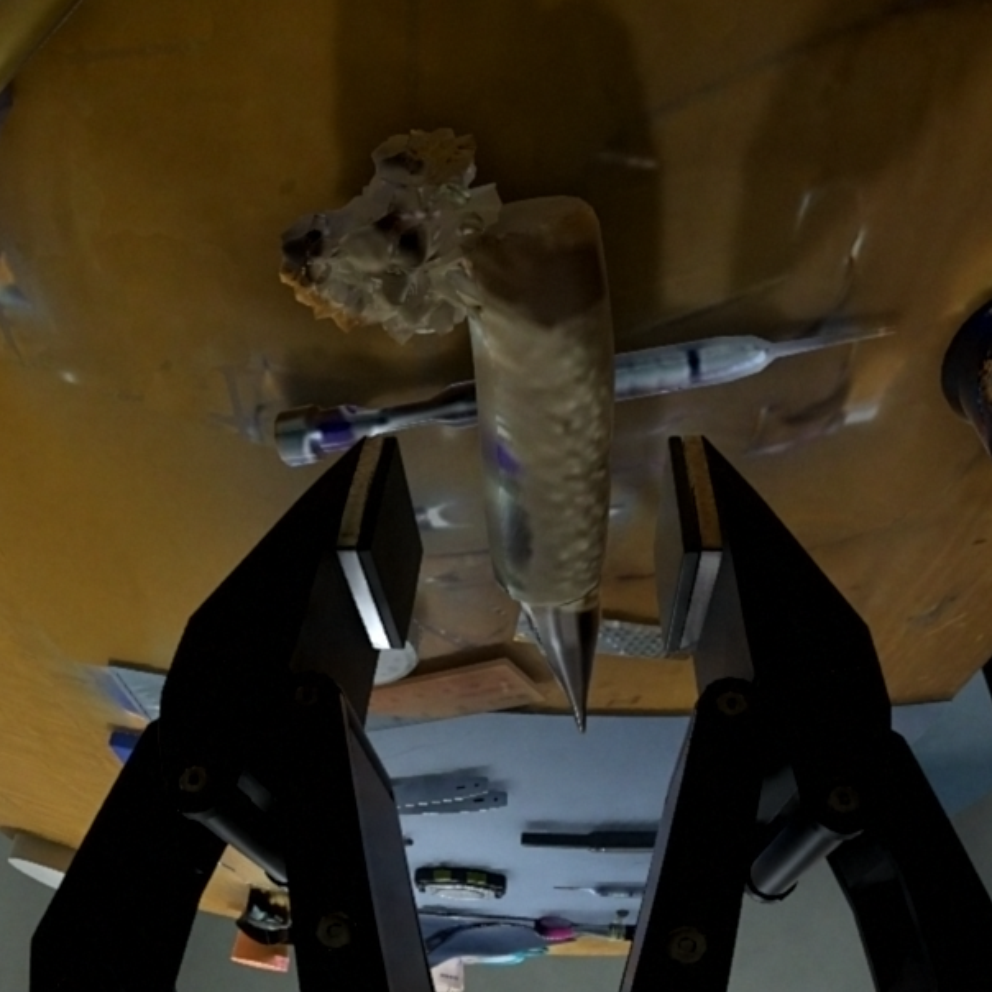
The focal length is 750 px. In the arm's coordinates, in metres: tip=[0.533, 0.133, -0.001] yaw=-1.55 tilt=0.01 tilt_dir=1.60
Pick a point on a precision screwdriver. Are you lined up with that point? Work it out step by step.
Precision screwdriver: at (720, 360)
Going straight down, the gripper lands at: (537, 437)
Gap right in the picture ≈ 0.030 m
Gap up in the picture ≈ 0.014 m
Picture right, in the arm's axes = (cos(yaw), sin(yaw)) = (cos(-1.55), sin(-1.55)) = (0.021, -1.000)
Picture up, in the arm's axes = (-sin(yaw), cos(yaw)) = (1.000, 0.021)
Move = gap right * picture right + gap up * picture up = 0.030 * (0.021, -1.000) + 0.014 * (1.000, 0.021) = (0.015, -0.030) m
New position = tip + move = (0.533, 0.133) + (0.015, -0.030) = (0.548, 0.103) m
Length of the move = sqrt(0.015^2 + (-0.030)^2) = 0.034 m
Lined up (within 0.02 m)? 0.034 >= 0.02, so no
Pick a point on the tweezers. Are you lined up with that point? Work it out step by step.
Tweezers: at (478, 799)
Going straight down, the gripper lands at: (537, 437)
Gap right in the picture ≈ -0.027 m
Gap up in the picture ≈ -0.184 m
Picture right, in the arm's axes = (cos(yaw), sin(yaw)) = (cos(-1.55), sin(-1.55)) = (0.021, -1.000)
Picture up, in the arm's axes = (-sin(yaw), cos(yaw)) = (1.000, 0.021)
Move = gap right * picture right + gap up * picture up = -0.027 * (0.021, -1.000) + (-0.184) * (1.000, 0.021) = (-0.185, 0.023) m
New position = tip + move = (0.533, 0.133) + (-0.185, 0.023) = (0.348, 0.156) m
Length of the move = sqrt((-0.185)^2 + 0.023^2) = 0.186 m
Lined up (within 0.02 m)? 0.186 >= 0.02, so no
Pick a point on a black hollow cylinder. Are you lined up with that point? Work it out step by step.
Black hollow cylinder: at (974, 375)
Going straight down, the gripper lands at: (537, 437)
Gap right in the picture ≈ 0.077 m
Gap up in the picture ≈ 0.015 m
Picture right, in the arm's axes = (cos(yaw), sin(yaw)) = (cos(-1.55), sin(-1.55)) = (0.021, -1.000)
Picture up, in the arm's axes = (-sin(yaw), cos(yaw)) = (1.000, 0.021)
Move = gap right * picture right + gap up * picture up = 0.077 * (0.021, -1.000) + 0.015 * (1.000, 0.021) = (0.017, -0.077) m
New position = tip + move = (0.533, 0.133) + (0.017, -0.077) = (0.550, 0.056) m
Length of the move = sqrt(0.017^2 + (-0.077)^2) = 0.079 m
Lined up (within 0.02 m)? 0.079 >= 0.02, so no
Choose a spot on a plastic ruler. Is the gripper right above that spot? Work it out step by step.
Plastic ruler: at (478, 682)
Going straight down, the gripper lands at: (537, 437)
Gap right in the picture ≈ -0.018 m
Gap up in the picture ≈ -0.094 m
Picture right, in the arm's axes = (cos(yaw), sin(yaw)) = (cos(-1.55), sin(-1.55)) = (0.021, -1.000)
Picture up, in the arm's axes = (-sin(yaw), cos(yaw)) = (1.000, 0.021)
Move = gap right * picture right + gap up * picture up = -0.018 * (0.021, -1.000) + (-0.094) * (1.000, 0.021) = (-0.094, 0.016) m
New position = tip + move = (0.533, 0.133) + (-0.094, 0.016) = (0.439, 0.149) m
Length of the move = sqrt((-0.094)^2 + 0.016^2) = 0.095 m
Lined up (within 0.02 m)? 0.095 >= 0.02, so no
